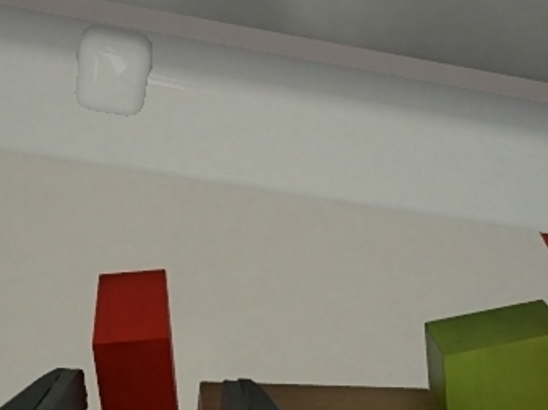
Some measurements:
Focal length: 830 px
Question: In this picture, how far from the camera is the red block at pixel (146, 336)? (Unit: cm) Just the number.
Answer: 13.8

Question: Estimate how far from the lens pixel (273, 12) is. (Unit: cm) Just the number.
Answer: 14.7

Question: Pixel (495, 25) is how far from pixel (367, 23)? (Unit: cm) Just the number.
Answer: 2.3

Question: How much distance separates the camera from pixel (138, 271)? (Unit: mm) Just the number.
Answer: 160

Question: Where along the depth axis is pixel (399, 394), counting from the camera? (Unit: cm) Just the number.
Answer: 17.7

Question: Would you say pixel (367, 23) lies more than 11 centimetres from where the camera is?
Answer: Yes.

